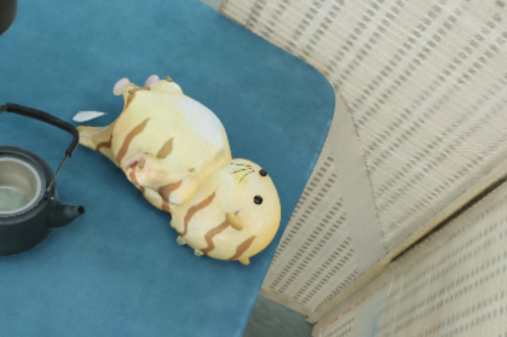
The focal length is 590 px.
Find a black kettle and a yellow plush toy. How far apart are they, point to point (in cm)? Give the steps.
Black kettle: at (18, 227), depth ~ 51.4 cm
Yellow plush toy: at (242, 218), depth ~ 57.1 cm
Offset in the image plane ~ 18.8 cm
Depth offset = 57.1 - 51.4 = 5.7 cm
Straight-line distance = sqrt(offset in the image plane**2 + depth offset**2) = sqrt(18.8**2 + 5.7**2) = 19.6 cm
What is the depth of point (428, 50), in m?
0.789
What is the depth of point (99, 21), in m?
0.734
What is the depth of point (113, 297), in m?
0.567
